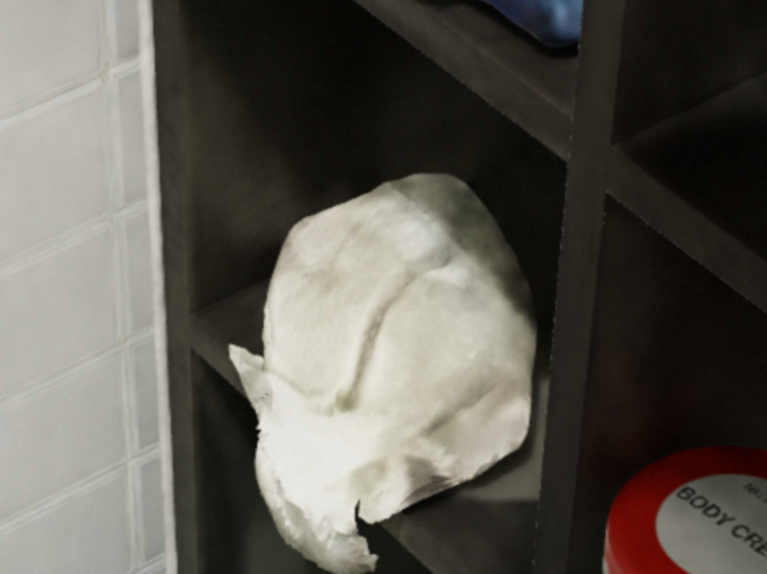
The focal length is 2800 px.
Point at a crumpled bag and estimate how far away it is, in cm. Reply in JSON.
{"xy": [386, 314], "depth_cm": 116.5}
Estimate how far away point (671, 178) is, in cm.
90.4
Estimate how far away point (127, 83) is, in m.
1.172
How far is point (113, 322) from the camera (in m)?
1.254
